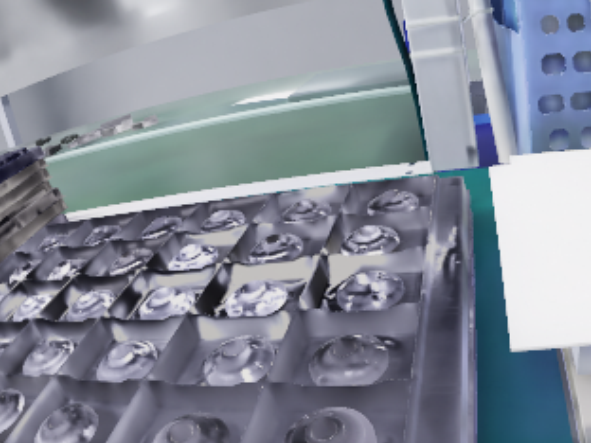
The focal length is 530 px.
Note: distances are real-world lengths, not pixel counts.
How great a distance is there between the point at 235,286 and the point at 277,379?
0.113 meters

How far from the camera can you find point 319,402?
221 mm

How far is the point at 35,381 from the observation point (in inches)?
11.10

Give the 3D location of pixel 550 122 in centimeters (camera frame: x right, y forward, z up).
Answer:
(21.1, 40.5, 8.7)

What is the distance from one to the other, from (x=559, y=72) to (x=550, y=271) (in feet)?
0.801

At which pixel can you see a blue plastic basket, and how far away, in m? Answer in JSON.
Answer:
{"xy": [527, 57], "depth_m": 0.387}

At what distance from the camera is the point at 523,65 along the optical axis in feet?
1.280

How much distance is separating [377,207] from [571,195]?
137 millimetres

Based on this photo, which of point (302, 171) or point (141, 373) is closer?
point (141, 373)

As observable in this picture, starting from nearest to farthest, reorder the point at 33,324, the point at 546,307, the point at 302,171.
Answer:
the point at 546,307, the point at 33,324, the point at 302,171

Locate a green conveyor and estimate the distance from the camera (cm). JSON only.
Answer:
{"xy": [332, 148], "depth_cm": 66.8}

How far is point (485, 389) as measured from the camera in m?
0.235

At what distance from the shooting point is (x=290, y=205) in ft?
1.418

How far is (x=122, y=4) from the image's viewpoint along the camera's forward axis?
1.402 meters

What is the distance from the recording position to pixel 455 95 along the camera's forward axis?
0.466m

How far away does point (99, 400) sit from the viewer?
266mm

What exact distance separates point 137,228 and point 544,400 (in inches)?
14.55

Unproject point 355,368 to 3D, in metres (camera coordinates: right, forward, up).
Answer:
(0.026, 0.230, -0.066)

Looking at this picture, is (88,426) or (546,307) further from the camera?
(88,426)
